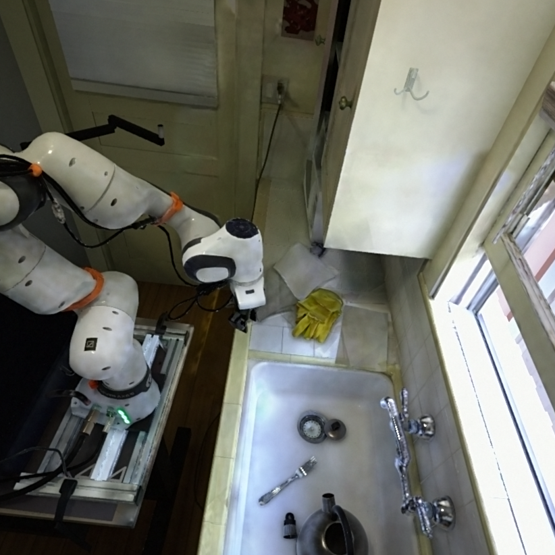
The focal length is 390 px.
additional distance the yellow gloves at 314,324 beyond the steel kettle at 331,543	0.28 m
camera-to-spot at pixel 60,525 distance	0.87 m
sensor-to-light grey sheet at 302,272 distance	1.53 m
depth gap the spot at pixel 271,54 vs the spot at pixel 390,470	0.52 m
the spot at pixel 28,123 depth estimate	1.92 m
